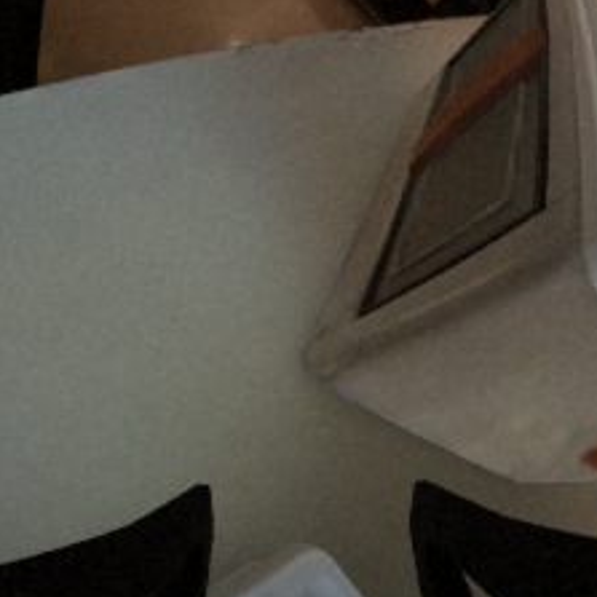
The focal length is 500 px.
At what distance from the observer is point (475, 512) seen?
0.079m

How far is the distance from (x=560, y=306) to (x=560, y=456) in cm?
22.5

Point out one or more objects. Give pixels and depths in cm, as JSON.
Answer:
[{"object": "white plastic storage container", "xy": [520, 384], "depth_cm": 26.9}]

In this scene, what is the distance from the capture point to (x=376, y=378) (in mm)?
343

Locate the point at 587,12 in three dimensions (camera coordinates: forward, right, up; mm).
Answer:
(253, 197, 176)

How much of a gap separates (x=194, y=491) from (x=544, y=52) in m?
0.333

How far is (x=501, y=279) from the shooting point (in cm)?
21.2

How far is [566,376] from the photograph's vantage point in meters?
0.244

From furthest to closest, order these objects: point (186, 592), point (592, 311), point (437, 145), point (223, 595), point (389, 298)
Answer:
point (437, 145)
point (389, 298)
point (223, 595)
point (592, 311)
point (186, 592)

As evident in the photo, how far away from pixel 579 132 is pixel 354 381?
23.1 centimetres

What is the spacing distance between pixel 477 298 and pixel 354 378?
152mm

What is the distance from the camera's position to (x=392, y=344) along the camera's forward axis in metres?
0.291

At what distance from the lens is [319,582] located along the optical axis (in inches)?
9.99

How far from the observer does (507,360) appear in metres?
0.251

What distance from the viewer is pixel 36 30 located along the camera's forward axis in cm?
48.6

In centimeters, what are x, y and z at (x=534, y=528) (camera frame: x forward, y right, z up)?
(6.6, 3.4, -3.7)

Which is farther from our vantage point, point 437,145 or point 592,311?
point 437,145

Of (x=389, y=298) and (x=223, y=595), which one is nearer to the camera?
(x=223, y=595)
